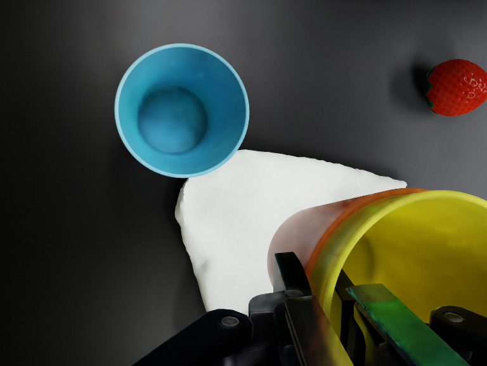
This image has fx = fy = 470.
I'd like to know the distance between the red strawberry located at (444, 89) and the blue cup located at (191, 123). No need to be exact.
20 cm.
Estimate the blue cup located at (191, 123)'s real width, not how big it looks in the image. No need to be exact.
8 cm.
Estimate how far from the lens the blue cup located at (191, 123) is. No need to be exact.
36 cm.
